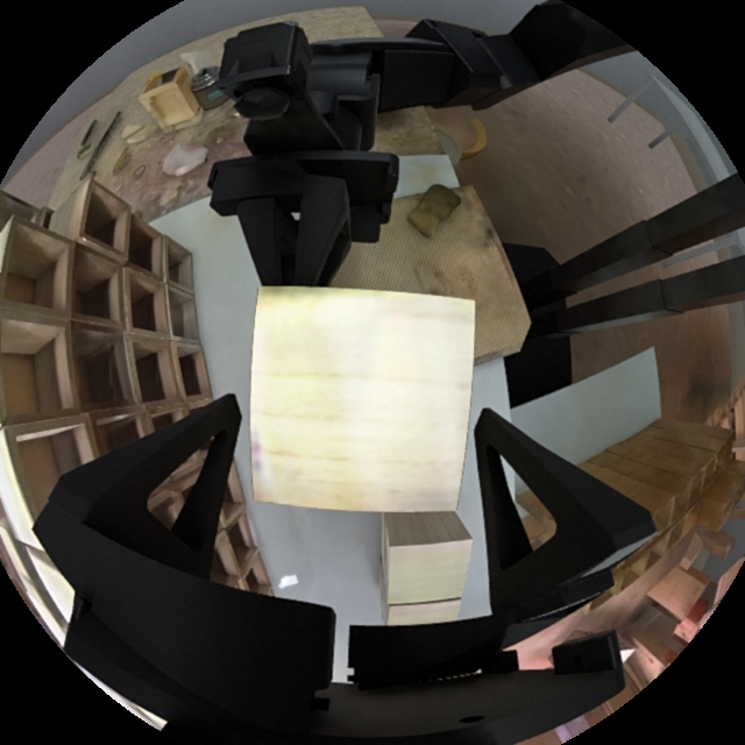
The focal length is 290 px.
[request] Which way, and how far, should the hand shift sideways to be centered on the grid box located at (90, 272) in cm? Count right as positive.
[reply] -32.7
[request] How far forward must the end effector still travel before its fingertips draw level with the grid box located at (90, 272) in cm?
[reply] 15.0
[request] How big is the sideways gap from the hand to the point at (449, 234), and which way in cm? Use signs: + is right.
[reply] 12.5
